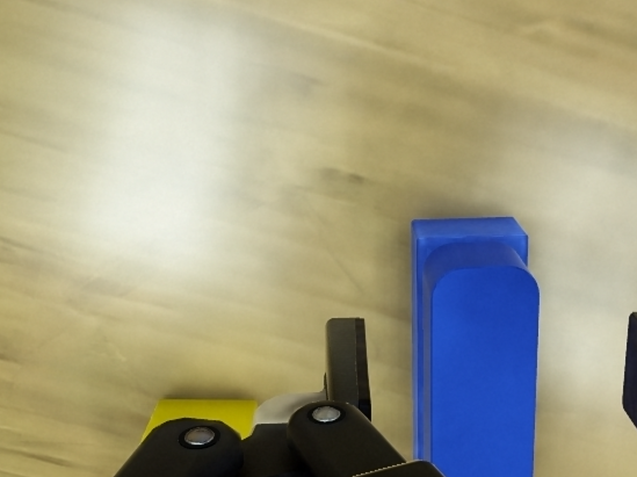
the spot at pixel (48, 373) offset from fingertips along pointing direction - 76 millimeters
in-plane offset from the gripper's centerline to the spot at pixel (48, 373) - 124 millimeters left / 41 millimeters down
